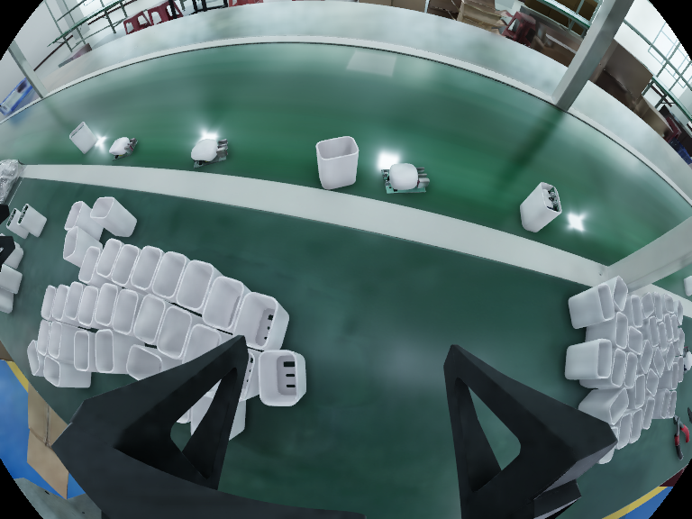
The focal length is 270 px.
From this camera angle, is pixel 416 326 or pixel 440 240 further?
pixel 440 240

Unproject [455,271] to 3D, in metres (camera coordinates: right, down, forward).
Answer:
(0.117, 0.013, 0.277)

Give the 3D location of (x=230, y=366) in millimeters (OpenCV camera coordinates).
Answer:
(-45, 41, 94)

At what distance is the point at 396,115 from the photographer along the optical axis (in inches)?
14.65

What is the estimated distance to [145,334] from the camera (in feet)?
0.673

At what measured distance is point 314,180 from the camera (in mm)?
321

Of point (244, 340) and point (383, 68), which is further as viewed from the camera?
point (383, 68)

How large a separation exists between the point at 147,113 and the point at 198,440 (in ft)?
1.892

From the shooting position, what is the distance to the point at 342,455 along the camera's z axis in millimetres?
208

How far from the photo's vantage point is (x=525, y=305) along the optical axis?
26.4 centimetres

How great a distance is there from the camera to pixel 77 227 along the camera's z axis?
0.228 meters

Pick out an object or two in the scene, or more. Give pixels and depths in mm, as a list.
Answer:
- white housing [541, 204]: 265 mm
- circuit board [396, 181]: 301 mm
- empty housing [166, 285]: 226 mm

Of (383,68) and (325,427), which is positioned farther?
(383,68)

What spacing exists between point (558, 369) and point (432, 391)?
0.164 m

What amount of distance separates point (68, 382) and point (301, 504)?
288 millimetres

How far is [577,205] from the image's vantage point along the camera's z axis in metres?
0.328

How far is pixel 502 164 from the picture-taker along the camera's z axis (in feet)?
1.136

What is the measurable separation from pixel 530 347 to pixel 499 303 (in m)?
0.064
